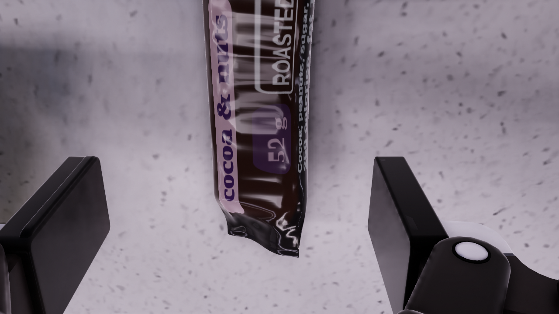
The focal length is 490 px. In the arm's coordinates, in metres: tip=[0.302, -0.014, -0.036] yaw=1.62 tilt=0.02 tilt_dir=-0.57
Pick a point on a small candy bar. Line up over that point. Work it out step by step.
Small candy bar: at (253, 184)
Where the gripper would land: (251, 115)
Gap right in the image ≈ 0.000 m
Gap up in the image ≈ -0.028 m
Image right, in the arm's axes = (cos(yaw), sin(yaw)) = (cos(1.62), sin(1.62)) = (-0.049, 0.999)
Image up, in the arm's axes = (-sin(yaw), cos(yaw)) = (-0.999, -0.049)
Move = gap right × image right + gap up × image up = 0.000 × (-0.049, 0.999) + (-0.028) × (-0.999, -0.049) = (0.028, 0.001) m
Target = tip + move = (0.302, -0.014) + (0.028, 0.001) = (0.330, -0.013) m
Distance to move = √(0.028² + 0.001²) = 0.028 m
Lined up already (within 0.02 m)? 0.028 ≥ 0.02, so no
